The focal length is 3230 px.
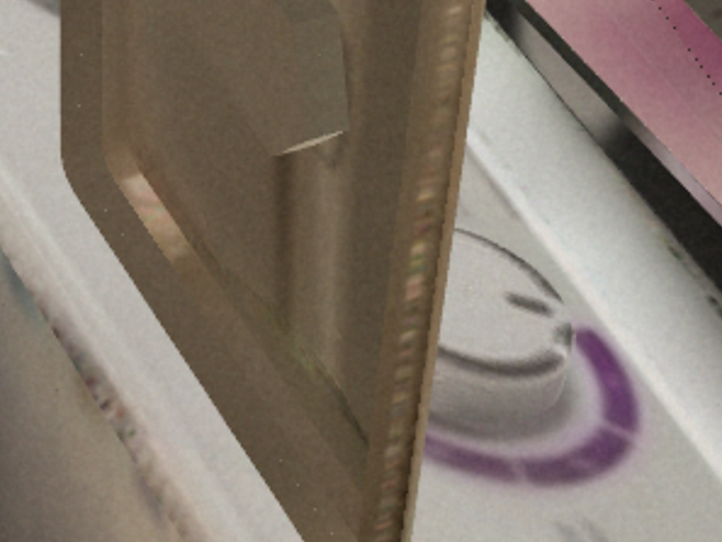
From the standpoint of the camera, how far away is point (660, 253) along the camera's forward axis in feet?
2.29

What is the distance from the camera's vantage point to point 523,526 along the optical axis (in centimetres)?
60.6

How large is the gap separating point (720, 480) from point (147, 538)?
0.397 feet

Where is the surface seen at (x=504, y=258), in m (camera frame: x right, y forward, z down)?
(0.029, 0.654, -0.002)

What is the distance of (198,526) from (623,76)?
20.3 cm

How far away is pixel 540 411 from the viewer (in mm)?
636

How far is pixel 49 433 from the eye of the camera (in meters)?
0.63

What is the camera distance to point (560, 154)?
717mm

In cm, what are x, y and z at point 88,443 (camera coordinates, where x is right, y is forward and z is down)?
(-5.1, 60.6, 3.2)

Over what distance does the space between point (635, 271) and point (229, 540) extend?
0.15 meters

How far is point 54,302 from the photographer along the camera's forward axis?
60.9cm

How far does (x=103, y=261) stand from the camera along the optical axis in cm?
62.4

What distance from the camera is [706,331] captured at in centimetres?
68.1

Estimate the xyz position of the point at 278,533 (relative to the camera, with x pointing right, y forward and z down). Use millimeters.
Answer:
(-15, 579, 47)

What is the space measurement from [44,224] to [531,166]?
0.13 m

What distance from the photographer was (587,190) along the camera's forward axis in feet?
2.33
